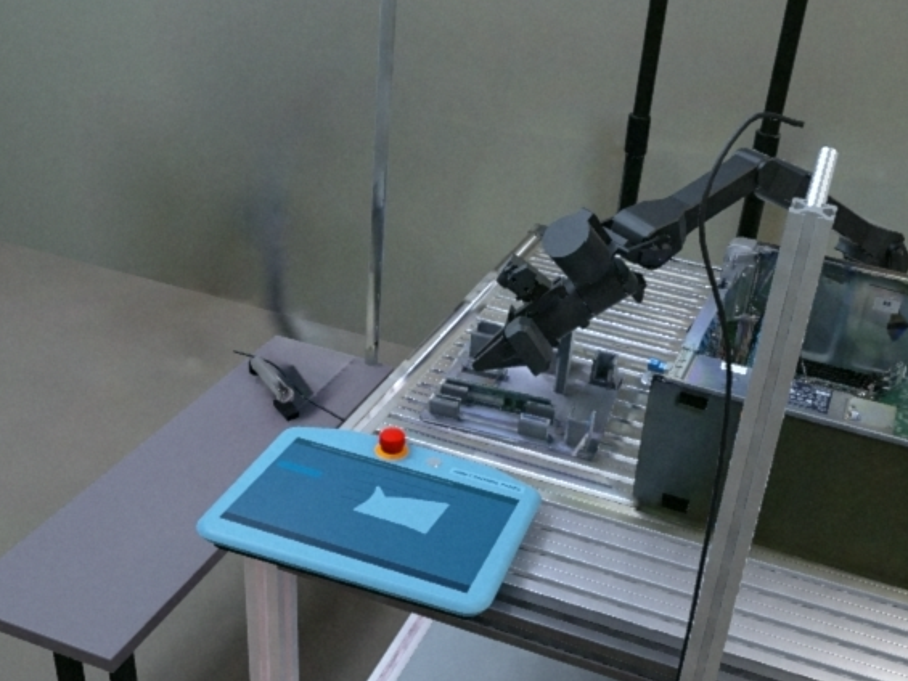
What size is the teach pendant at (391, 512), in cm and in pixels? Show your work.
Real size: about 29.8 cm
Edge pixels: (246, 470), (517, 549)
Size in the image = sqrt((517 - 246)^2 + (549 - 470)^2) = 282 px
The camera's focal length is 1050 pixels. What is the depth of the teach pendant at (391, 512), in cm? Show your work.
Distance from the camera = focal length * real size / size in the image = 1050 * 29.8 / 282 = 111.0 cm
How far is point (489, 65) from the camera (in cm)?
232.8
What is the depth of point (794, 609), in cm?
104.1
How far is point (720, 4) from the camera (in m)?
2.111
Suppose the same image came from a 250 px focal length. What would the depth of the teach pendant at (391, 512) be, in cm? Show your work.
Distance from the camera = focal length * real size / size in the image = 250 * 29.8 / 282 = 26.4 cm
